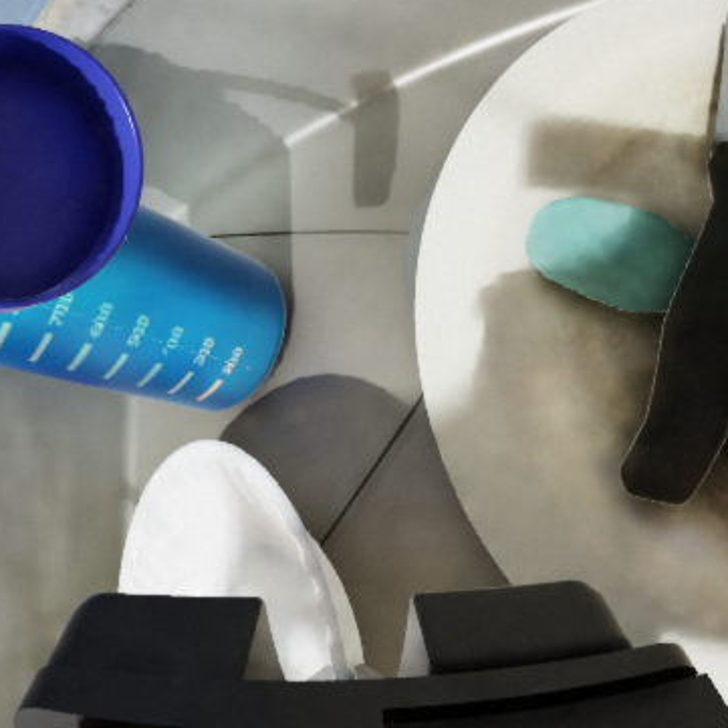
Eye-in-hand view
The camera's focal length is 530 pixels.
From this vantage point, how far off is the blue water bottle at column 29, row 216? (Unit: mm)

approx. 107 millimetres

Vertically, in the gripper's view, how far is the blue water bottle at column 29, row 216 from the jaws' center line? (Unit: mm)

132 millimetres up

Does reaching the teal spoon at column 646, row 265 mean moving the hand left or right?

right

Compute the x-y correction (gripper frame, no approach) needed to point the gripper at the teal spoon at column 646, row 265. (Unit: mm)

100 millimetres right / 118 millimetres up

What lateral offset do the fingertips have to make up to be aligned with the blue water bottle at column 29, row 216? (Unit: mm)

78 millimetres left

